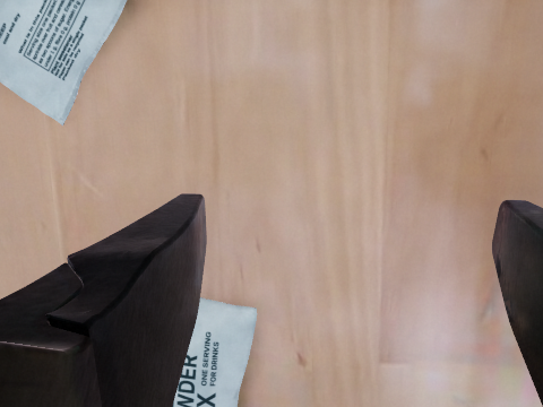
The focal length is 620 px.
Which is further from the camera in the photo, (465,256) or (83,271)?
(465,256)

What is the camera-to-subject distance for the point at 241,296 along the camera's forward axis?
18.3 centimetres

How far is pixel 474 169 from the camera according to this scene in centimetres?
16.6

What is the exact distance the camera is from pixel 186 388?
0.612 feet

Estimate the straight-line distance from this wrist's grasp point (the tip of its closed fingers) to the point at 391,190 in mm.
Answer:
63

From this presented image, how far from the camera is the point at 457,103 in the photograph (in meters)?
0.162

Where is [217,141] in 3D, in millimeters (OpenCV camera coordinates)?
(-15, -17, 172)

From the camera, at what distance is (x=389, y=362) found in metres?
0.184

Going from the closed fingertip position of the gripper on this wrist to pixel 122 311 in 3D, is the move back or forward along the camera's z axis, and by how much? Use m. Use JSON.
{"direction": "back", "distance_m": 0.041}

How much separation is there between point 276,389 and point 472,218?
0.255ft

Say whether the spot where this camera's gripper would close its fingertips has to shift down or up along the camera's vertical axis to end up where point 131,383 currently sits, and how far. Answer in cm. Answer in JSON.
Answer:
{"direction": "down", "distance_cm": 1.7}

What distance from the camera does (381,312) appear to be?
18.0 cm

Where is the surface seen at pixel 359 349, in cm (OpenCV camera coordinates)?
(2.6, 4.3, 18.4)

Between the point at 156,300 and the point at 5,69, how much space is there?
117 millimetres

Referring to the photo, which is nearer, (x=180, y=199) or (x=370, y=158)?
(x=180, y=199)

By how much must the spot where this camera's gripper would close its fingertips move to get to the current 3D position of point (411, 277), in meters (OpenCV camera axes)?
(0.024, 0.017, 0.066)

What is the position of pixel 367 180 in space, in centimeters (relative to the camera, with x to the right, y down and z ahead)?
(2.6, -0.6, 17.0)

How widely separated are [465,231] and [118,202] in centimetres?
9.8

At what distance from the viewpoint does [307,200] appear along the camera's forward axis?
0.173 m

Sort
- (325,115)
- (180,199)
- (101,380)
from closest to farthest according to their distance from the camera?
(101,380) < (180,199) < (325,115)

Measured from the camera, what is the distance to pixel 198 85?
0.551 feet

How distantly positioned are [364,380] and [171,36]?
4.47 inches

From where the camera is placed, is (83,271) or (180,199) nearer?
(83,271)

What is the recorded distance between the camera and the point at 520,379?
0.181 m

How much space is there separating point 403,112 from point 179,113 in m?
0.060

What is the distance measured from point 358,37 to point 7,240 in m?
0.117

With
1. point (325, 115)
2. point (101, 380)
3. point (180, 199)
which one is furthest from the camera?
point (325, 115)
